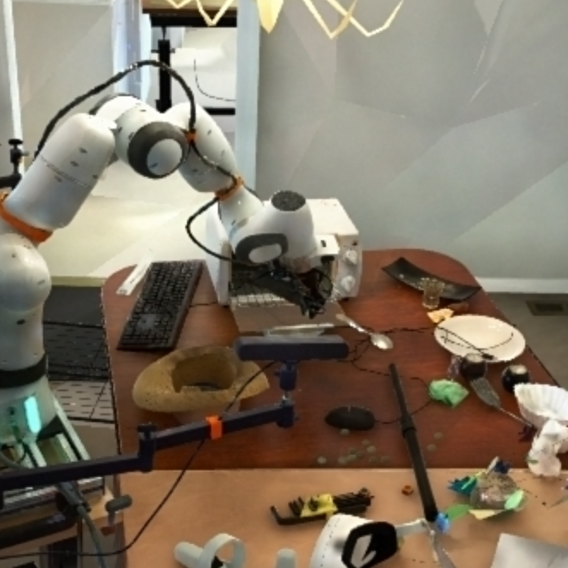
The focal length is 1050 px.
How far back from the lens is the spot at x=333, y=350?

Roughly 1.58 m

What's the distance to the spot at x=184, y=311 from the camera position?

Roughly 2.62 m

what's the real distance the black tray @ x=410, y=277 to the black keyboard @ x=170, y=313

Roughly 0.68 m

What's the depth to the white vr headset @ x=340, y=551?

Roughly 1.77 m

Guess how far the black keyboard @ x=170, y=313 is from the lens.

Roughly 2.60 m

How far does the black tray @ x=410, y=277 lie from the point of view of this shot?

Roughly 2.84 m

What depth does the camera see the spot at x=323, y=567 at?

Roughly 1.74 m

